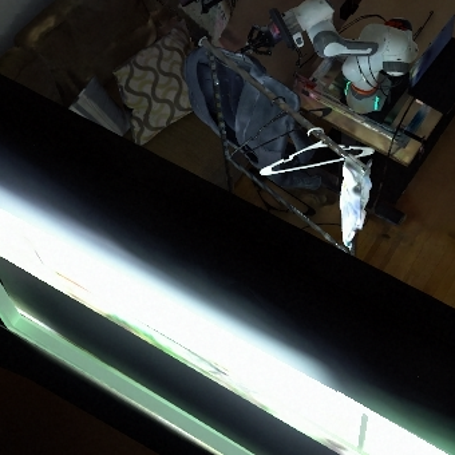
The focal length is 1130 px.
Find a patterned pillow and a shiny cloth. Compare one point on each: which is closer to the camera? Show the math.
Patterned pillow: at (155, 80), depth: about 506.5 cm
Shiny cloth: at (349, 216), depth: about 388.6 cm
Compare the depths: 388.6 < 506.5
Closer: shiny cloth
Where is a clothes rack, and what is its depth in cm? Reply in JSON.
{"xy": [220, 55], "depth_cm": 396.4}
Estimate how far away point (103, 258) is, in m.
2.931
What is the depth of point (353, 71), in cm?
454.2
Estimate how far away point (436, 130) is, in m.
5.609
